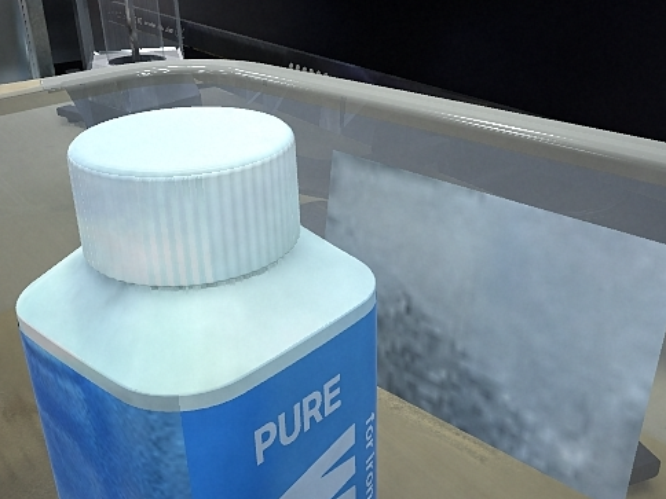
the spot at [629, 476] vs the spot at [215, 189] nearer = spot at [215, 189]
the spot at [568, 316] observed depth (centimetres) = 17.7
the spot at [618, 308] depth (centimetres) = 16.9
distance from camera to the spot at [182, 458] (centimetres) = 12.3
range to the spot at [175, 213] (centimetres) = 12.1
